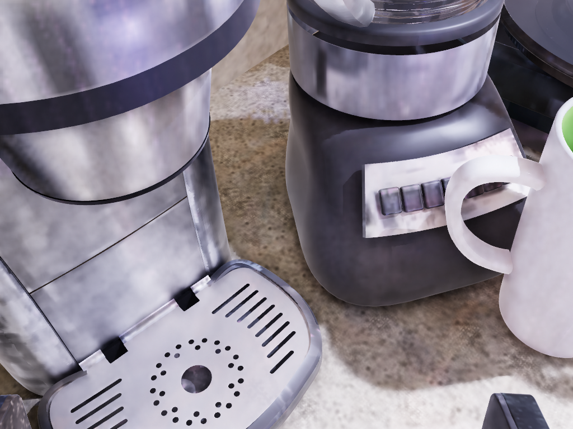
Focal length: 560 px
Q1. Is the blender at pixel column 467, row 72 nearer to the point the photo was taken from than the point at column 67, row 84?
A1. no

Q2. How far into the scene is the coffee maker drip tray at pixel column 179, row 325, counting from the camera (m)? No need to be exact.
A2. approximately 0.35 meters

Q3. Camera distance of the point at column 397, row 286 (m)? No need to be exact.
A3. approximately 0.36 meters

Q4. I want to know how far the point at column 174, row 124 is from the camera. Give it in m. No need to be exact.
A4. approximately 0.15 meters

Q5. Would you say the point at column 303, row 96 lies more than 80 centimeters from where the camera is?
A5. no

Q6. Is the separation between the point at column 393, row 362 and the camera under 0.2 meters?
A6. no

